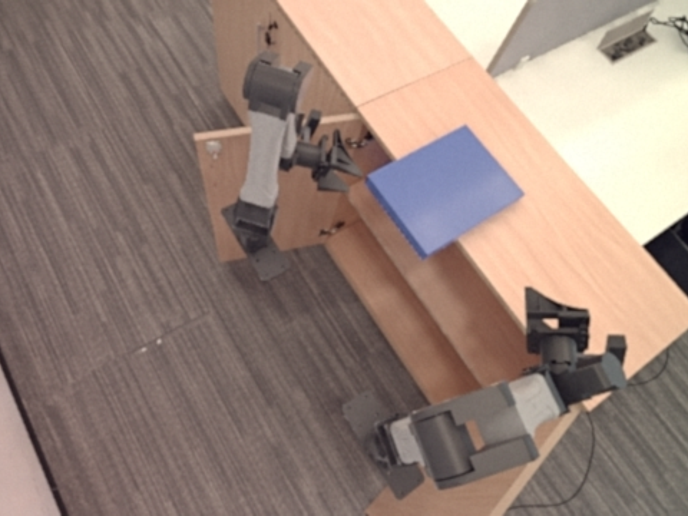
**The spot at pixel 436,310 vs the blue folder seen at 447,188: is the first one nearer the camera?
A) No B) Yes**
A)

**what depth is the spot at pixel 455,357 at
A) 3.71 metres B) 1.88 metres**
B)

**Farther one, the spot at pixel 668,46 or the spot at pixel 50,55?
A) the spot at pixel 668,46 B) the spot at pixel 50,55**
B)

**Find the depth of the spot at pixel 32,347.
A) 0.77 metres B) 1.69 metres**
B)

